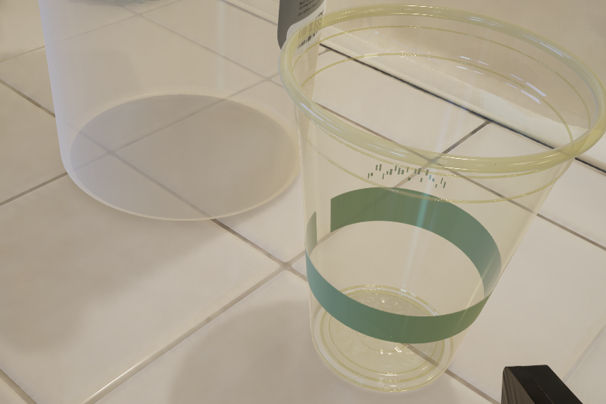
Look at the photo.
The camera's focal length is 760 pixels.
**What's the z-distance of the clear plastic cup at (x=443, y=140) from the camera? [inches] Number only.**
10.6

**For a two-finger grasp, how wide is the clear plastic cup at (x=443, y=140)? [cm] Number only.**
7.7

